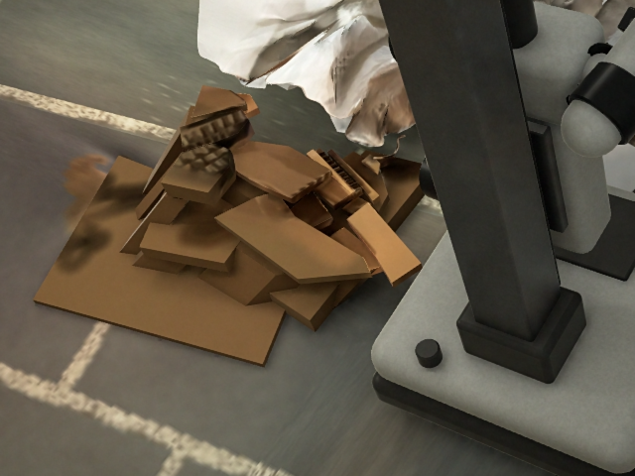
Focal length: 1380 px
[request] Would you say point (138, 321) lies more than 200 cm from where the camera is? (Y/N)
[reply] Y
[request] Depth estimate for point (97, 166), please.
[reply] 295 cm
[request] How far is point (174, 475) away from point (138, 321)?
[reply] 35 cm
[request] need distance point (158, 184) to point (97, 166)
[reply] 25 cm
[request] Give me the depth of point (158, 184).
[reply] 276 cm
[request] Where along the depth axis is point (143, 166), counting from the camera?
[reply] 290 cm
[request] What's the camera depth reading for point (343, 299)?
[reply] 255 cm
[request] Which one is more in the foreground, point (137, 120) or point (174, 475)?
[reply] point (174, 475)
